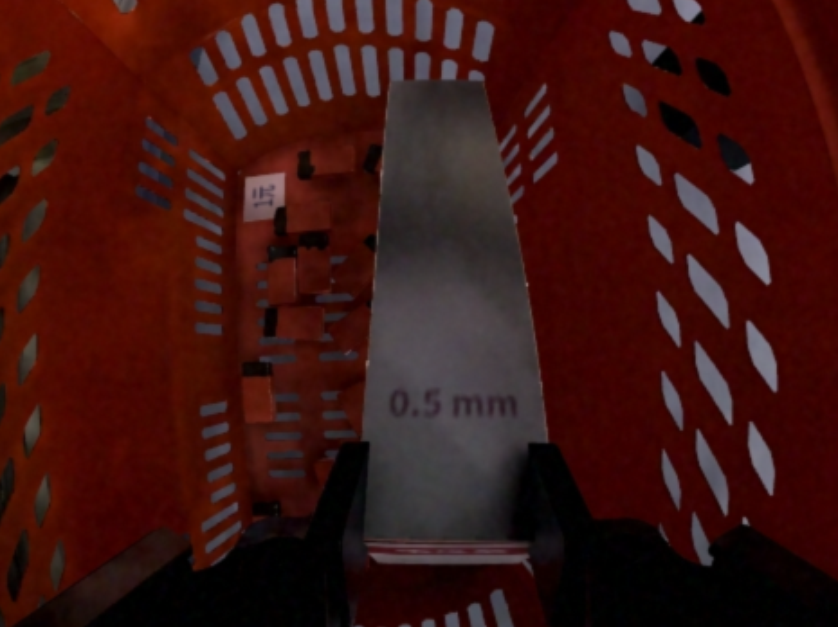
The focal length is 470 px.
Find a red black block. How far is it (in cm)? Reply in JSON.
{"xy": [316, 265], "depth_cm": 31.4}
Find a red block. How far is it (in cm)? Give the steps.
Position in the image: (260, 377)
Opposite edges: (256, 362), (261, 423)
Apparent size = sqrt((261 - 256)^2 + (423 - 362)^2) = 61 px
Real size: about 4.3 cm
Distance from the camera = focal length * real size / apparent size = 470 * 4.3 / 61 = 33.1 cm
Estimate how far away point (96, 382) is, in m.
0.181
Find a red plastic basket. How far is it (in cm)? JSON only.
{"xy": [815, 76], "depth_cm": 7.4}
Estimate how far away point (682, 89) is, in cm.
12.0
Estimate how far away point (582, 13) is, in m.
0.166
